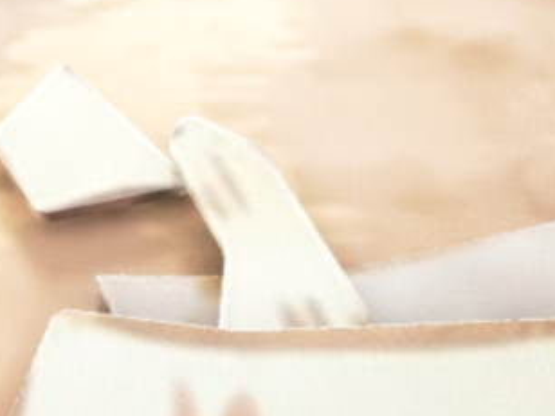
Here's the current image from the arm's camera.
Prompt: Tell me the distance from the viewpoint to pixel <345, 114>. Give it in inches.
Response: 8.2 in from the camera.

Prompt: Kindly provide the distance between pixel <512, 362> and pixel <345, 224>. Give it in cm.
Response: Estimated: 3.3 cm.

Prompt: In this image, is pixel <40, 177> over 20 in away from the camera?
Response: No

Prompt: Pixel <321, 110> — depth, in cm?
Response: Around 20.9 cm.

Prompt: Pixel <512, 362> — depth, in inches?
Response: Roughly 6.9 in.

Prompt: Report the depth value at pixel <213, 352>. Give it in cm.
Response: Approximately 17.7 cm.

